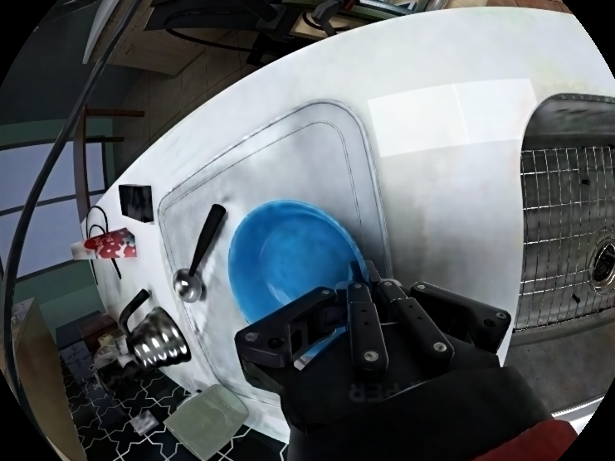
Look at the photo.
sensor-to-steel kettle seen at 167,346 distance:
39.0cm
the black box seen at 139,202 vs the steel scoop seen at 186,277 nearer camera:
The steel scoop
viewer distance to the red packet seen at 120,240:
40.0cm
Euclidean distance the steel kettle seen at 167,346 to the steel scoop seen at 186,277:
24.0cm
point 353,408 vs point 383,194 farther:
Point 383,194
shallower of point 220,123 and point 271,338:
Point 271,338
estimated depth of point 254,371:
8.1cm
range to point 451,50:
12.3cm
